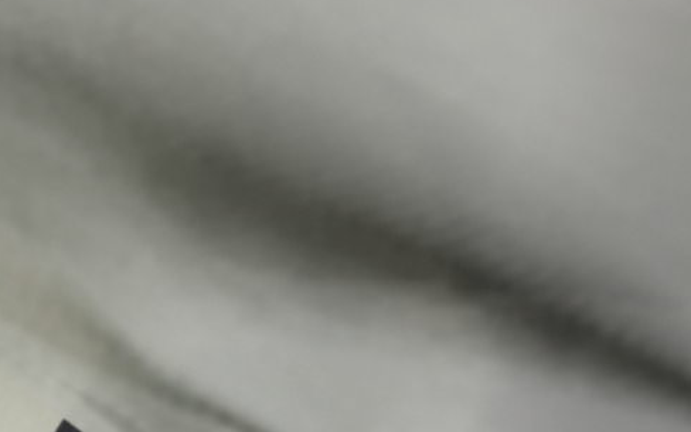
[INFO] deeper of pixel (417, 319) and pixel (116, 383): Pixel (116, 383)
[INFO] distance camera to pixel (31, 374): 0.24 m
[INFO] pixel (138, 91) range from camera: 0.05 m
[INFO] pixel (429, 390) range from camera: 0.08 m
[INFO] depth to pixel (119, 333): 0.12 m
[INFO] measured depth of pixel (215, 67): 0.05 m
